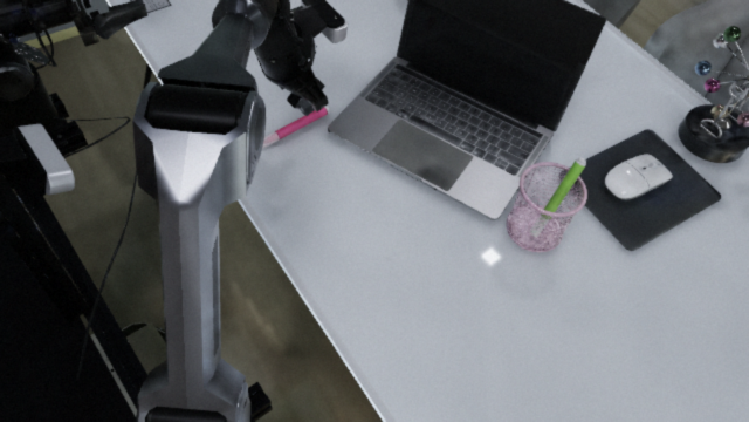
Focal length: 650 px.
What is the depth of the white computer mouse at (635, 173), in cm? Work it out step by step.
Real size: about 5.7 cm
Endpoints: (628, 159), (645, 193)
Apparent size = sqrt((645 - 628)^2 + (193 - 159)^2) = 38 px
Depth = focal length * real size / apparent size = 650 * 5.7 / 38 = 97.5 cm
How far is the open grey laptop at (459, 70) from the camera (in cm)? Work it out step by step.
Real size: about 29.3 cm
Endpoints: (400, 39), (559, 125)
Apparent size = sqrt((559 - 400)^2 + (125 - 39)^2) = 181 px
Depth = focal length * real size / apparent size = 650 * 29.3 / 181 = 105.2 cm
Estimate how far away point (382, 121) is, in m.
1.004
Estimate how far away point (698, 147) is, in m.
1.005
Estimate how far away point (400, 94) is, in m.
1.040
